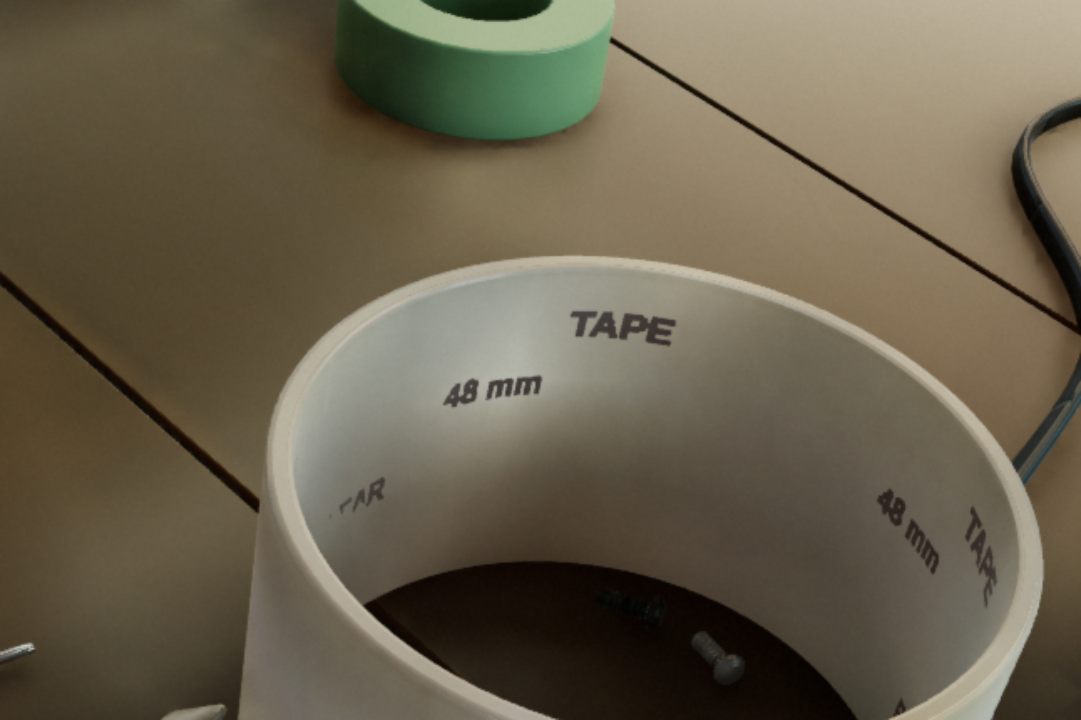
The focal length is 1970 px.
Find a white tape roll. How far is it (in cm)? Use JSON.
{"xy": [899, 519], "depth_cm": 24.8}
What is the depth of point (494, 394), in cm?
25.5
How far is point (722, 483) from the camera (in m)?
0.266
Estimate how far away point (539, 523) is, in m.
0.273
